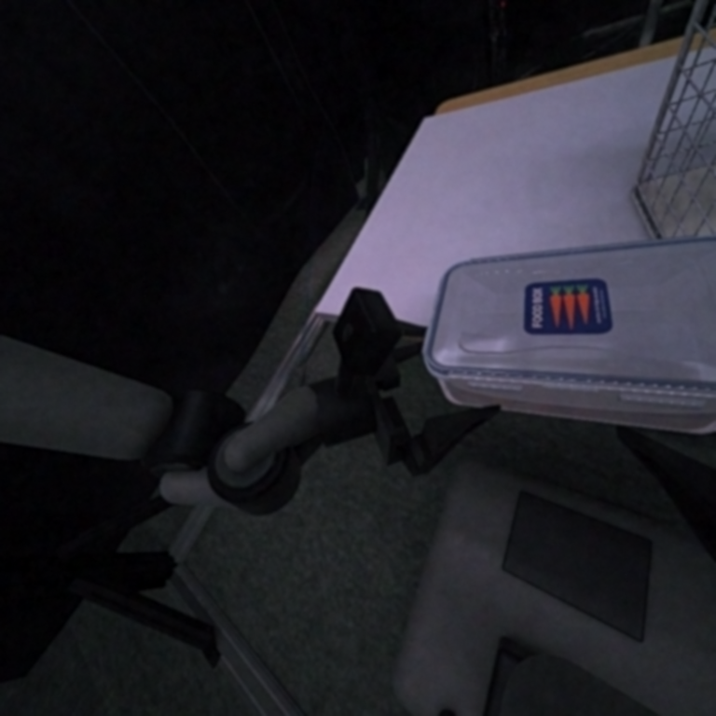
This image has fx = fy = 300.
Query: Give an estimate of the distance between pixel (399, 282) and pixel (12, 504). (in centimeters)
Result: 135.2
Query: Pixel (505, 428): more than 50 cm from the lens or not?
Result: yes
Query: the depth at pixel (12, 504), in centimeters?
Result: 92.6
